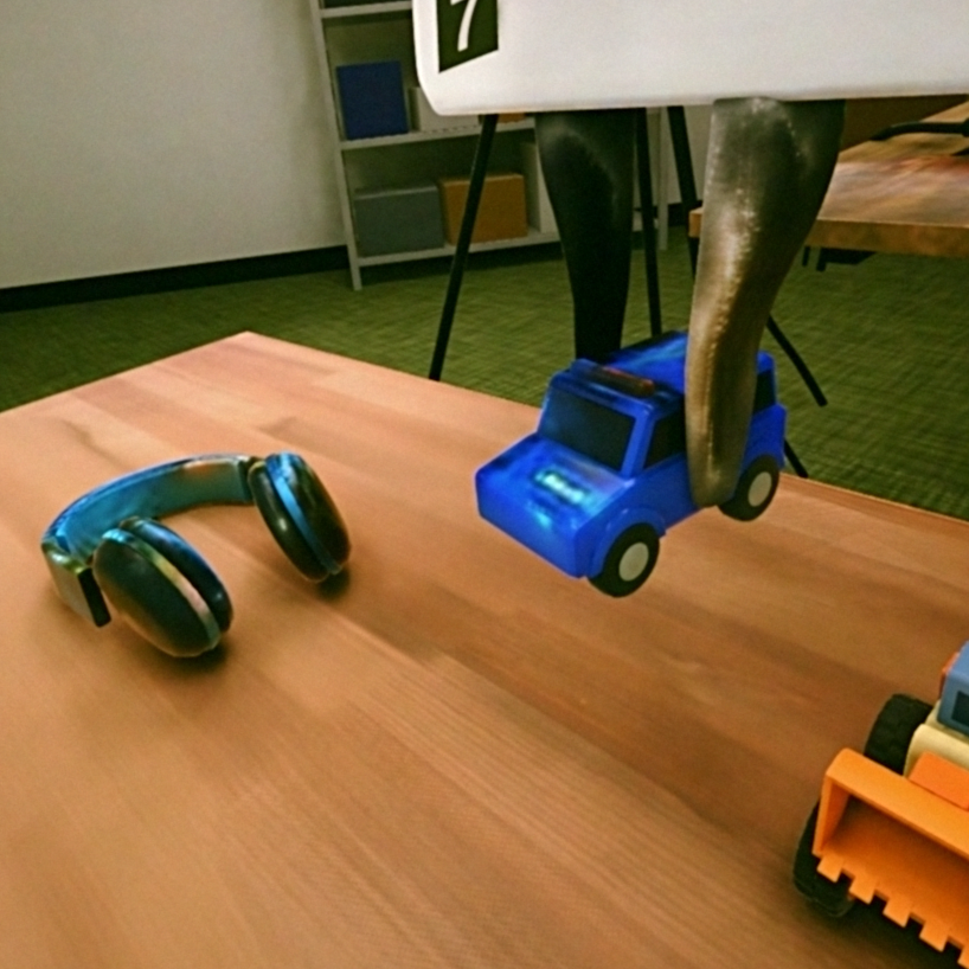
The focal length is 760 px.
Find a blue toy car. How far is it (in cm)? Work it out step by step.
Position in the image: (592, 416)
Edges: (546, 394), (694, 514)
Span in the image = √((694 − 546)² + (514 − 394)²) = 191 px
Real span ≈ 5.5 cm
Distance from the camera = focal length × real span ÷ span in the image = 760 × 5.5 ÷ 191 = 21.9 cm
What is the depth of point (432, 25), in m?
0.248
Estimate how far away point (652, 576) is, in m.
0.354
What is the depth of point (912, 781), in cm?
17.6
